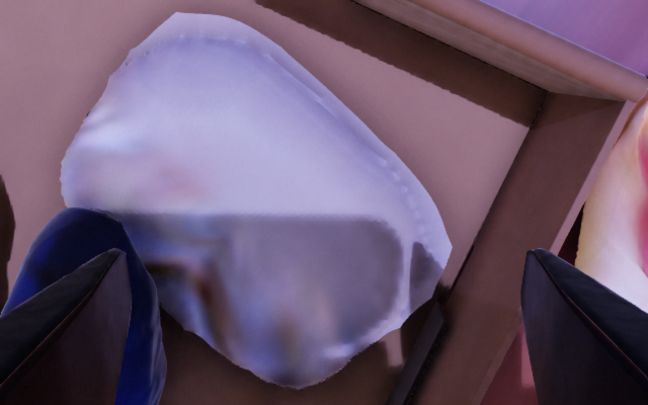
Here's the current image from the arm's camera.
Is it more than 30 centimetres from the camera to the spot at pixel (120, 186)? nope
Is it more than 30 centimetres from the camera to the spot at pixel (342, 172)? nope
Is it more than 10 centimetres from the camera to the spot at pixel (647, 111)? yep
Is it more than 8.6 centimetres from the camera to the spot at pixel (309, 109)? yep
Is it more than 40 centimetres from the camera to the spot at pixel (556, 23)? nope
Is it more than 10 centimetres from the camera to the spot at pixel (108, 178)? yep
